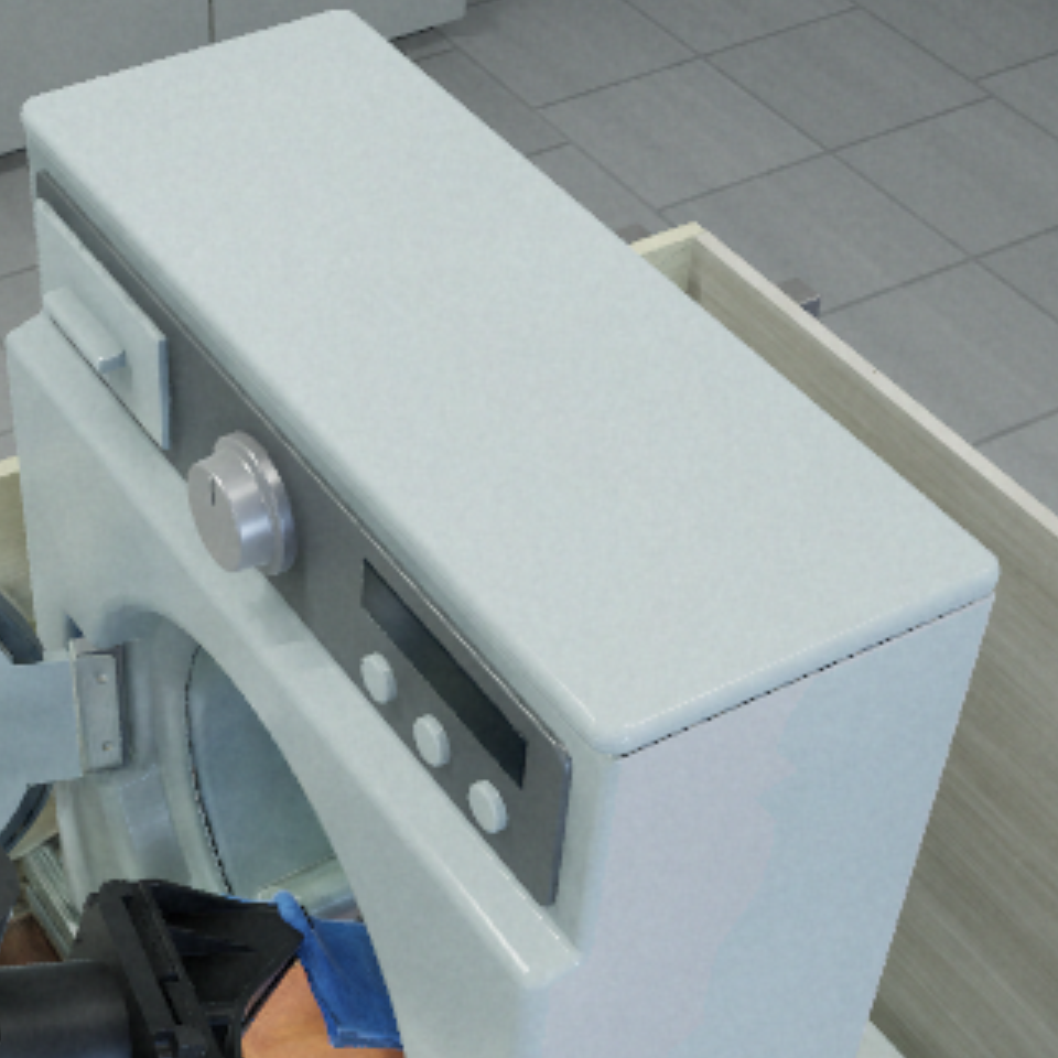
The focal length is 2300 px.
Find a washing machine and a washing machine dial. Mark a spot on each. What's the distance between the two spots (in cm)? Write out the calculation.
Washing machine: at (709, 600), depth: about 65.2 cm
Washing machine dial: at (252, 524), depth: about 74.6 cm
Difference across the image: about 13.3 cm
Depth difference = 74.6 - 65.2 = 9.4 cm
Distance = sqrt(difference across the image^2 + depth difference^2) = sqrt(13.3^2 + 9.4^2) = 16.3 cm
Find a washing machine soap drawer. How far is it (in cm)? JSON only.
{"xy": [100, 328], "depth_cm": 83.0}
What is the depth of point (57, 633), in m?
0.993
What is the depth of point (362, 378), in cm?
72.6
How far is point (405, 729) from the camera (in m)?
0.729
